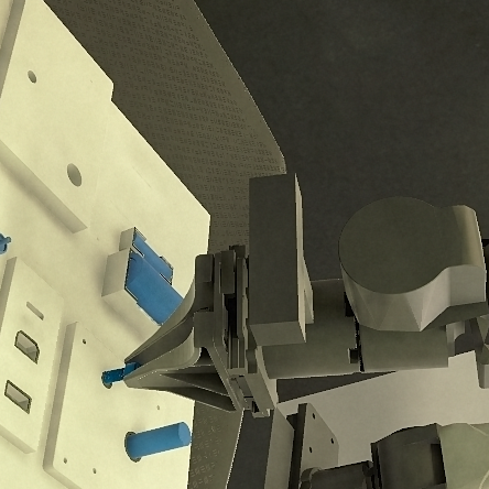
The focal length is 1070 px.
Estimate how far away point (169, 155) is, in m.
0.927
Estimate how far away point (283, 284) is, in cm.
54.7
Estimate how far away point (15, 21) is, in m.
0.747
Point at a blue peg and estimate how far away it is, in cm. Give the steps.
Pixel: (136, 443)
Endpoints: (126, 448), (190, 432)
Size in pixels = sqrt((190 - 126)^2 + (448 - 432)^2) = 66 px
Physical size: about 4.5 cm
Depth = focal length * physical size / size in pixels = 1070 * 4.5 / 66 = 73.0 cm
